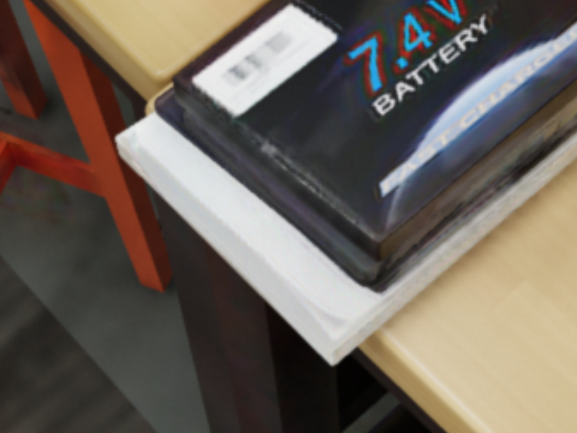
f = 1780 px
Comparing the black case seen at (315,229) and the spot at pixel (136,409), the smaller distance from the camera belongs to the black case seen at (315,229).
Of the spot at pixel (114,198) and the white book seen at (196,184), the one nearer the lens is the white book seen at (196,184).
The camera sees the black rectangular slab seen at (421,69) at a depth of 78 cm.
